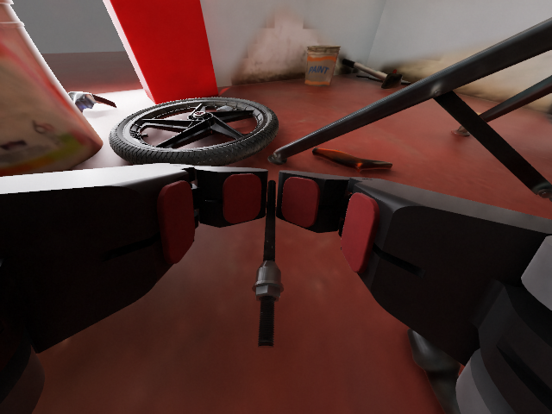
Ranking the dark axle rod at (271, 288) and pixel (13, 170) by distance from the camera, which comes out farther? pixel (13, 170)
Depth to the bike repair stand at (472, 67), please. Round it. The camera is 21cm from the bike repair stand at (472, 67).
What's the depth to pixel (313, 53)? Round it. It's roughly 100cm from the lens.
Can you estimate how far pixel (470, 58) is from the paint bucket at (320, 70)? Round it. Approximately 106cm.
